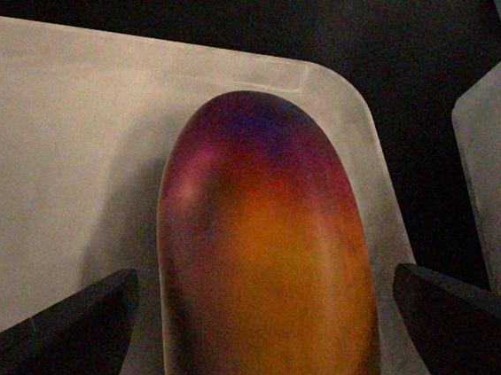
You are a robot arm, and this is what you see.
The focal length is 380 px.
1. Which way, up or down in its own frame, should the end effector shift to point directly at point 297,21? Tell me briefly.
Move up.
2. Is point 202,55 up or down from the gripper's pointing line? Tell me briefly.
You'd move up.
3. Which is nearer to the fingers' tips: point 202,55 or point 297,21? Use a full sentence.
Of point 297,21 and point 202,55, the fingertips are closer to point 202,55.
